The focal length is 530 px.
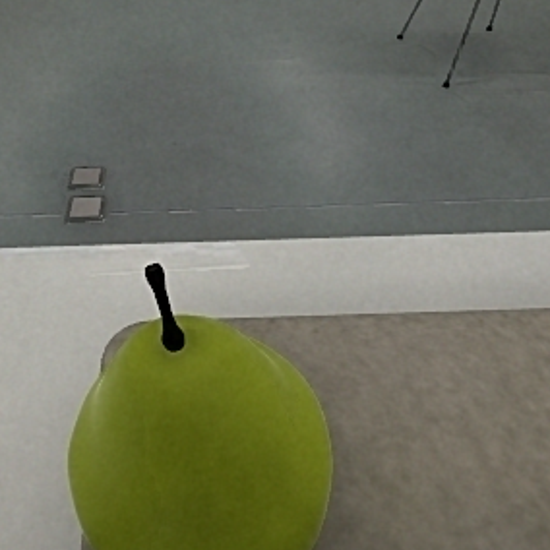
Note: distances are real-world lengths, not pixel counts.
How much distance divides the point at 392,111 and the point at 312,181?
0.500 meters

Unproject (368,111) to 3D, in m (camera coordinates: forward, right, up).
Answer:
(1.865, 0.302, 0.582)

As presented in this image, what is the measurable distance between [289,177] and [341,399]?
142.6 cm

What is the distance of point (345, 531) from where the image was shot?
6.95 inches

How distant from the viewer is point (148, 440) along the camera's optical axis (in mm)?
117

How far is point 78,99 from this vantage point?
5.889ft

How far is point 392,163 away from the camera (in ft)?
5.482

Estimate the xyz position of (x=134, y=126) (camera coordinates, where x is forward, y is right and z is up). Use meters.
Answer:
(1.704, -0.488, 0.517)

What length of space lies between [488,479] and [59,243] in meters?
1.306

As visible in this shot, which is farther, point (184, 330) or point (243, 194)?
point (243, 194)

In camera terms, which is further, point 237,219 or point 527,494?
point 237,219

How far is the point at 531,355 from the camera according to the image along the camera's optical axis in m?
0.227

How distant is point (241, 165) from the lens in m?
1.606

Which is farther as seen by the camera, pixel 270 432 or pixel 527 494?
pixel 527 494

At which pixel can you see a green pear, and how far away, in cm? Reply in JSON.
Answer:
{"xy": [212, 409], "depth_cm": 11.9}

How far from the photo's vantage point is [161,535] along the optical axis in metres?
0.120

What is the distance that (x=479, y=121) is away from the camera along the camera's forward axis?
186.6 cm

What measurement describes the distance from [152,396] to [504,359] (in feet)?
0.499
